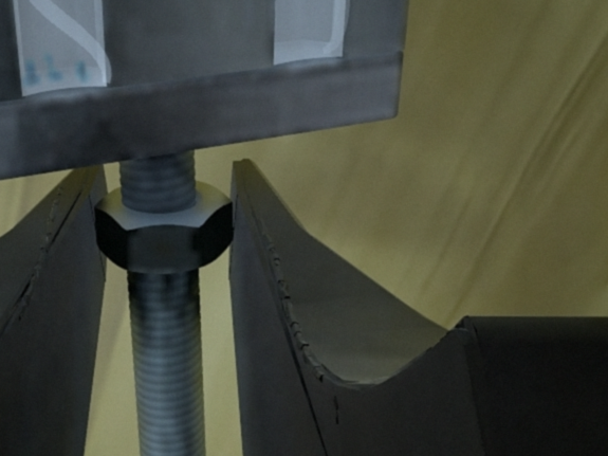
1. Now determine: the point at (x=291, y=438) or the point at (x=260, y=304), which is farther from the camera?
The point at (x=260, y=304) is deeper.
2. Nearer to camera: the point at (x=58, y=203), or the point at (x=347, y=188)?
The point at (x=58, y=203) is the nearer one.
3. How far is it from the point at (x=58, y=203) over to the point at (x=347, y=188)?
About 17.2 centimetres.
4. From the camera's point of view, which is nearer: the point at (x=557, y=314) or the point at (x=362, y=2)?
The point at (x=362, y=2) sits closer.
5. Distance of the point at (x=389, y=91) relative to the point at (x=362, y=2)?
Just about 1.3 centimetres.
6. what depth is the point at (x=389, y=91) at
The depth is 12.3 centimetres.
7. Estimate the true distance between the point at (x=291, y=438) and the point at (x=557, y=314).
About 24.2 centimetres apart.
